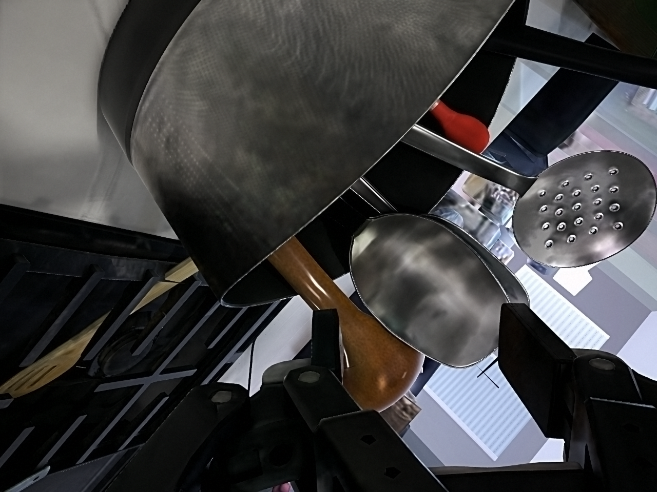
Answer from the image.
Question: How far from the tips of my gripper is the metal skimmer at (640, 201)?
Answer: roughly 0.236 m

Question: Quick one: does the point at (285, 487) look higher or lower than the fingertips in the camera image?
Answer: lower

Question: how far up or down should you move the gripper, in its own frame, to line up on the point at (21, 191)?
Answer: 0.016 m up

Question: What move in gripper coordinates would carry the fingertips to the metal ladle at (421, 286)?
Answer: 0.030 m right, 0.037 m down, 0.139 m forward

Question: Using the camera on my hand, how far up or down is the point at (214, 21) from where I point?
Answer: 0.101 m up

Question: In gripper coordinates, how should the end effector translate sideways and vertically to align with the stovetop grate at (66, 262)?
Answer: 0.186 m left, 0.033 m down

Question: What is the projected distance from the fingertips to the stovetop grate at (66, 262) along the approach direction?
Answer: roughly 0.178 m

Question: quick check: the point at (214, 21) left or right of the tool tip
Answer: left

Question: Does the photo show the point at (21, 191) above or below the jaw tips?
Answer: above

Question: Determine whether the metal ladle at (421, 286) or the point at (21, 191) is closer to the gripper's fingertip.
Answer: the metal ladle at (421, 286)

